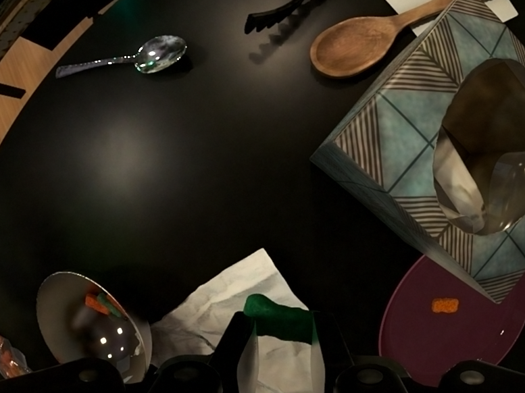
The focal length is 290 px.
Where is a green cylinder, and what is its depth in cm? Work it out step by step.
Location: (275, 319)
Edges: (243, 311), (312, 328)
Span in the image = sqrt((312 - 243)**2 + (328 - 311)**2) = 71 px
Physical span ~ 2.2 cm
Distance from the camera = focal length * physical span / span in the image = 290 * 2.2 / 71 = 9.0 cm
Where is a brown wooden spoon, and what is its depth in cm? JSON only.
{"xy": [340, 59], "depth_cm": 20.9}
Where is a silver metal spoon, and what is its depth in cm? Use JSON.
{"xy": [148, 56], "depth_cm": 21.1}
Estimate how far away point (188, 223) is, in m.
0.24
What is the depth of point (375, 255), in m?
0.24
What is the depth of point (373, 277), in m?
0.25
